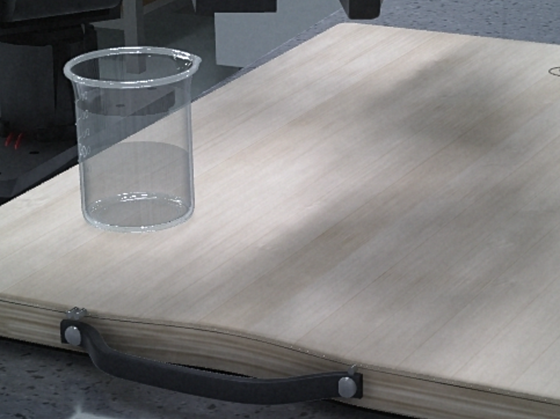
how far is it the point at x=201, y=365 to the clear glass beaker at x=120, y=97
(Unit: cm)
Answer:
11.1 centimeters.
From the camera, how far is the point at x=480, y=369, in cm?
Answer:
63.3 centimeters.
I'd like the distance from the camera to the clear glass beaker at x=120, y=97. (Unit: cm)
Answer:
73.4 centimeters.
Judge whether the point at x=362, y=272 lies more than 100 centimeters away from the camera. (Y/N)
Answer:
N.
Quick one: depth of the point at x=239, y=265, in cm?
Answer:
72.2 centimeters.
Please tell me the depth of the point at x=201, y=365 as seen from the camera. (Unit: cm)
Answer:
67.8 centimeters.
distance from camera to the point at x=291, y=221, in cm?
Answer:
76.3 centimeters.
